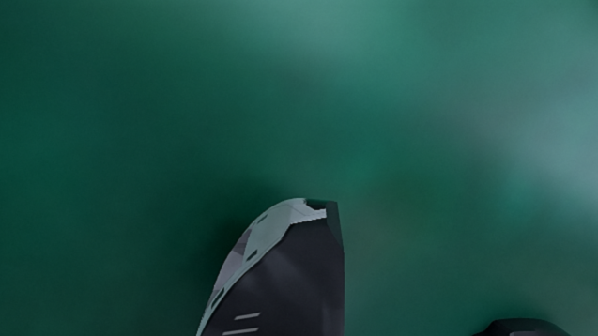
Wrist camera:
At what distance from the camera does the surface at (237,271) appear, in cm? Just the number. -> 14.0
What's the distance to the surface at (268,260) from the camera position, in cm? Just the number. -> 13.4
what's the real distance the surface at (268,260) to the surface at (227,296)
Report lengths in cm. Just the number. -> 1.6
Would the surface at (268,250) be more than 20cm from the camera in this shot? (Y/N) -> N
